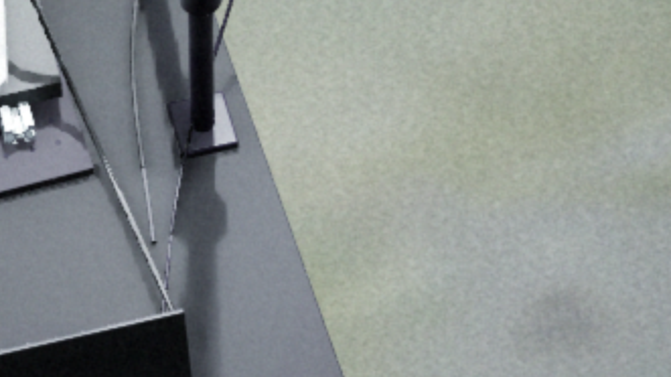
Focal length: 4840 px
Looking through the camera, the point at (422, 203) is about 5.40 m away.
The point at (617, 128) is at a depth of 5.45 m.
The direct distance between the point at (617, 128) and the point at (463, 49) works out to 0.20 m.
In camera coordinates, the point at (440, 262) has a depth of 5.36 m.
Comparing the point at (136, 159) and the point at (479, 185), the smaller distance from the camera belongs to the point at (136, 159).
